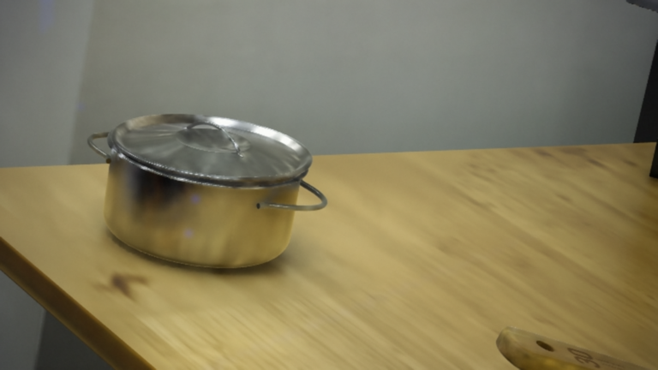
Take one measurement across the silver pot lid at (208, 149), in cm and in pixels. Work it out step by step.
Actual size ≈ 12.0 cm
Opposite edges: (111, 137), (312, 162)
Apparent size = √((312 − 111)² + (162 − 137)²) = 203 px
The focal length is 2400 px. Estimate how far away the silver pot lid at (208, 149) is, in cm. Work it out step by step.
Depth = focal length × actual size ÷ apparent size = 2400 × 12.0 ÷ 203 = 141.9 cm
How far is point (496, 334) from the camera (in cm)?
138.0
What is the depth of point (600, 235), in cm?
158.3
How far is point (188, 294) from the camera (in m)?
1.36
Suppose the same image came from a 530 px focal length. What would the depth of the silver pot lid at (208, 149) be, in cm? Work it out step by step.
Depth = focal length × actual size ÷ apparent size = 530 × 12.0 ÷ 203 = 31.3 cm
